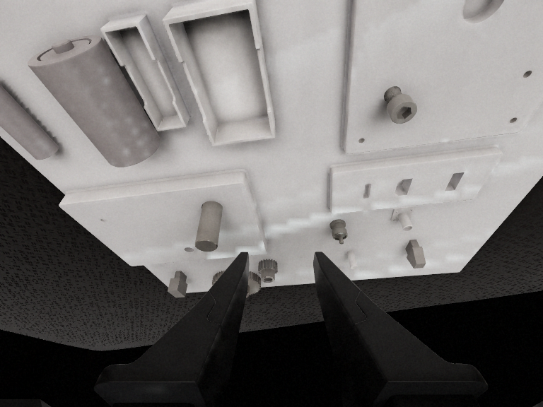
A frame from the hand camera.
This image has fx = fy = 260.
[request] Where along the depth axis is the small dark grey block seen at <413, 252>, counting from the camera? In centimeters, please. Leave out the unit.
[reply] 26.9
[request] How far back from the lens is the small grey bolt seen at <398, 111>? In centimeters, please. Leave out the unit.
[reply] 14.0
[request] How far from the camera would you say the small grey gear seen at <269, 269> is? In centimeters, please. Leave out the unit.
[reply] 29.9
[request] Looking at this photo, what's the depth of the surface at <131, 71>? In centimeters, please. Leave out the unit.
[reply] 13.6
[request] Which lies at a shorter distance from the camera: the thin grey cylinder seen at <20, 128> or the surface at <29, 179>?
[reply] thin grey cylinder seen at <20, 128>
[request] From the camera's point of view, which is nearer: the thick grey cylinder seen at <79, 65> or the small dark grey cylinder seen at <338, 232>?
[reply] thick grey cylinder
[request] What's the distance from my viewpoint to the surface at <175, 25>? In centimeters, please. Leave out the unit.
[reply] 11.8
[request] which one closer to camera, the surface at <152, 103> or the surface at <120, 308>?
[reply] surface at <152, 103>
